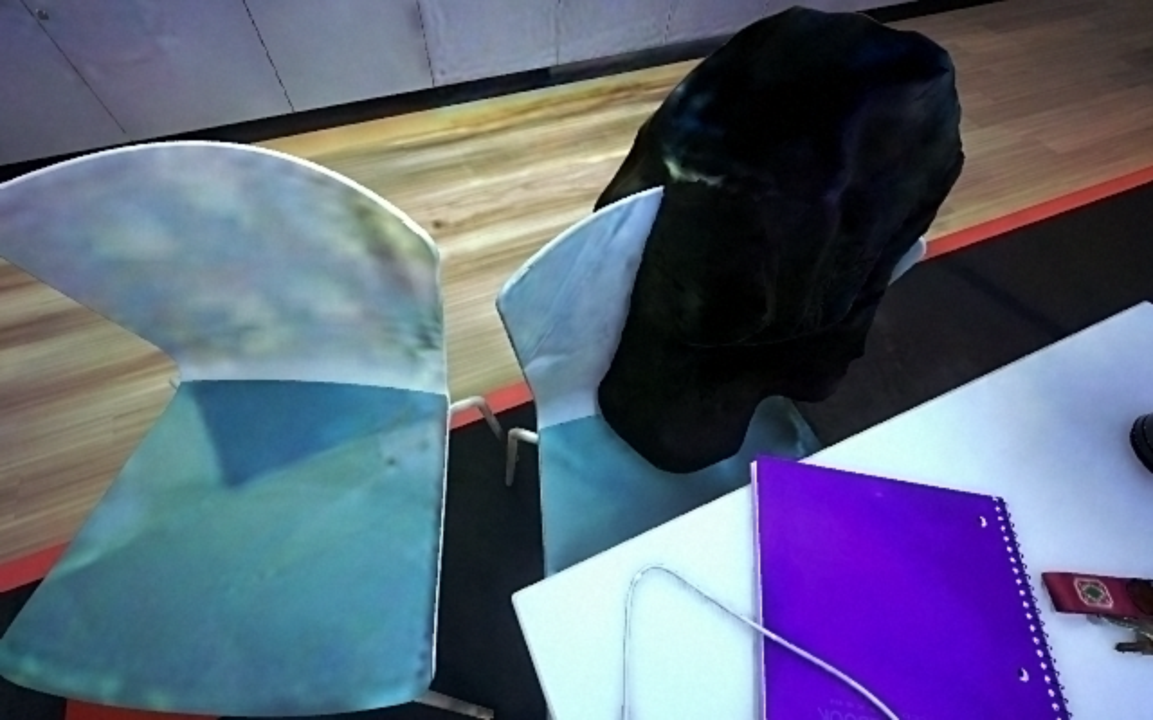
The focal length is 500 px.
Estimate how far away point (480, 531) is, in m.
1.098
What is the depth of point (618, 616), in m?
0.360
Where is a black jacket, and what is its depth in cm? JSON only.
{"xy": [829, 101], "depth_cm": 40.5}
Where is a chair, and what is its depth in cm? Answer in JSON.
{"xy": [281, 564], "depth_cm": 60.5}
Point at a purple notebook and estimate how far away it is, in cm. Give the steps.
Position in the image: (919, 632)
Edge pixels: (755, 587), (1034, 587)
Apparent size = 1034 - 755 = 279 px
Actual size: about 21.4 cm
Distance from the camera = focal length * actual size / apparent size = 500 * 21.4 / 279 = 38.4 cm
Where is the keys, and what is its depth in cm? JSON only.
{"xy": [1134, 596], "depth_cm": 37.9}
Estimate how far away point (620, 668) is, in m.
0.343
